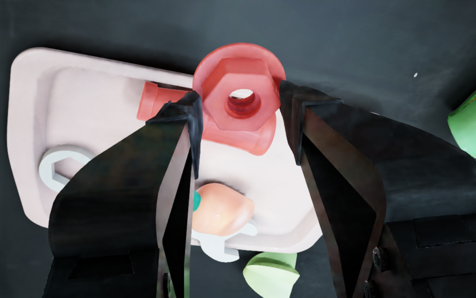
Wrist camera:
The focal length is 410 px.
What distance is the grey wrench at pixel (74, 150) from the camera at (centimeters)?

25.1 centimetres

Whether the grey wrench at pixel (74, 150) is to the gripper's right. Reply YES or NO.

NO

